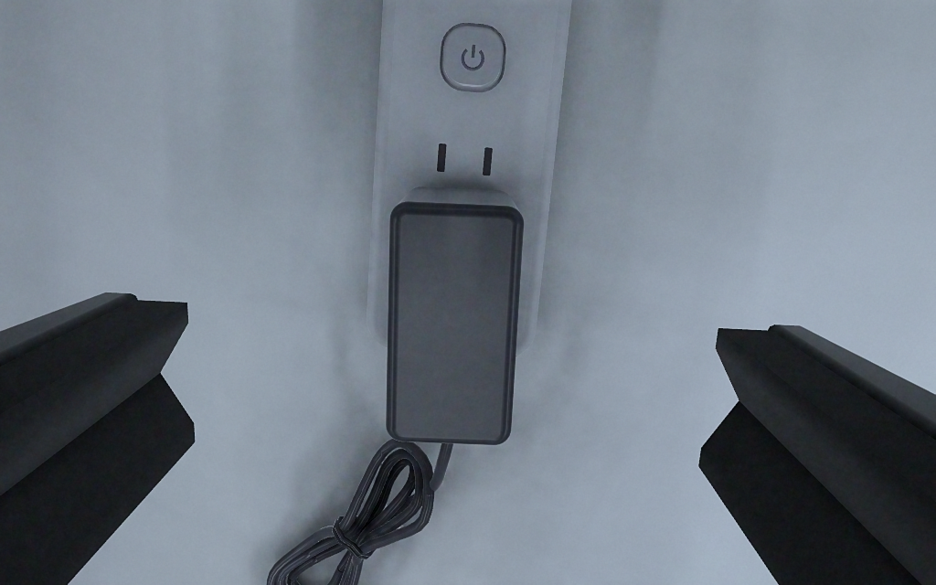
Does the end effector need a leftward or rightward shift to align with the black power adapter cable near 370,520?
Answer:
Left
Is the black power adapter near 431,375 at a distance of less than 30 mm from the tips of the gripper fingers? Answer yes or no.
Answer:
No
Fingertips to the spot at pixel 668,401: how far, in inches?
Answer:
About 5.8 in
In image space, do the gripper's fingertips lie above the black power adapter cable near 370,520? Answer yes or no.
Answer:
Yes
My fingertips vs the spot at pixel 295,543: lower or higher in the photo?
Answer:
Higher
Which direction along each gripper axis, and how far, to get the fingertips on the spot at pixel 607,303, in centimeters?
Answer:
4.9 cm to the right, 2.1 cm down and 11.5 cm forward
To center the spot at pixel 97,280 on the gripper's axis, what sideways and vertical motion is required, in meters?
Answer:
0.123 m to the left and 0.013 m down
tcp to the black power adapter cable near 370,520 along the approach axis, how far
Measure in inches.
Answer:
About 3.9 in
